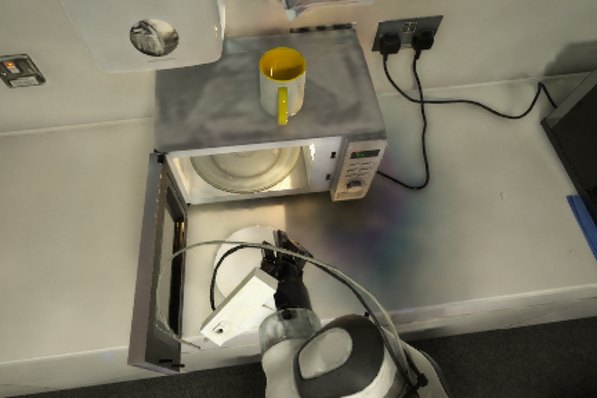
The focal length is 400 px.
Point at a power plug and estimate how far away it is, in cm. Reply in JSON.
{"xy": [390, 43], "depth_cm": 91.4}
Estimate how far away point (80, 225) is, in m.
0.94
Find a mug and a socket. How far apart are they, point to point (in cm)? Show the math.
Mug: pixel (289, 94), depth ≈ 70.5 cm
Socket: pixel (406, 39), depth ≈ 94.0 cm
Offset across the image ≈ 34.2 cm
Depth offset = 94.0 − 70.5 = 23.5 cm
Total distance = √(offset across the image² + depth offset²) = √(34.2² + 23.5²) = 41.5 cm
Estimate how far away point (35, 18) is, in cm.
77.7
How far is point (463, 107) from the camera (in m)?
1.09
